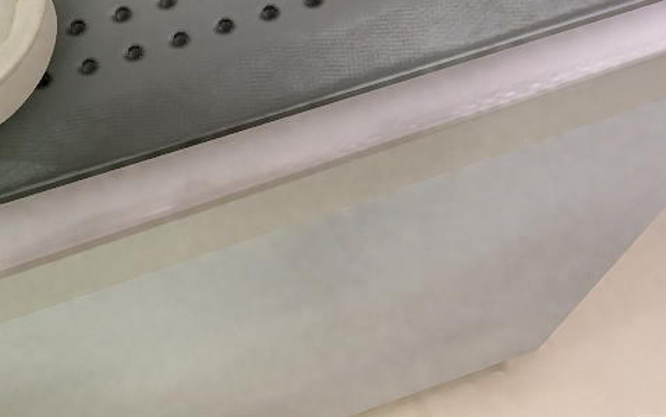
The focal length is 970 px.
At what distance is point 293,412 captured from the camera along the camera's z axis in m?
0.821

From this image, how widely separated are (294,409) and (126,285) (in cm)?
42.1

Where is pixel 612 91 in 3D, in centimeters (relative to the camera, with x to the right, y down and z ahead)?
(8.0, -3.4, 28.5)

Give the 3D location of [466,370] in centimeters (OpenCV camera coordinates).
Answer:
(12.8, 15.5, 93.5)

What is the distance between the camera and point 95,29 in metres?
0.268

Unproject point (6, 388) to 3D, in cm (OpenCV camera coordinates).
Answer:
(-16.7, 9.2, 48.8)

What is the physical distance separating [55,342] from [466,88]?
0.873ft

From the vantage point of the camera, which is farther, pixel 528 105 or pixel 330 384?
pixel 330 384

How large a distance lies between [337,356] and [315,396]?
0.119 metres

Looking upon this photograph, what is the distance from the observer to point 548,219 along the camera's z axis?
0.559 m

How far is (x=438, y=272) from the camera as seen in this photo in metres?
0.579

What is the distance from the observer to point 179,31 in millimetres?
268

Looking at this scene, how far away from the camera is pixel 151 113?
0.849 ft

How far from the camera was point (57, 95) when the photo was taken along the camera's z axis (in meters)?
0.260

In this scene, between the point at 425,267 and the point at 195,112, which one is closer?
the point at 195,112

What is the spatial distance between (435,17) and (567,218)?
0.323m

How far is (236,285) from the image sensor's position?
1.540 feet

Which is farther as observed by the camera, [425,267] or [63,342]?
[425,267]

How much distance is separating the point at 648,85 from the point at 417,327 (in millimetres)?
418

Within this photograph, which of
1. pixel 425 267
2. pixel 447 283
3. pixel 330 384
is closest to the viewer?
pixel 425 267

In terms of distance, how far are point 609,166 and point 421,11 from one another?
267 millimetres

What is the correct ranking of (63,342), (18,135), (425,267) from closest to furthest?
1. (18,135)
2. (63,342)
3. (425,267)

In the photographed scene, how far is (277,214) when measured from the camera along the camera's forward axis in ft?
0.909
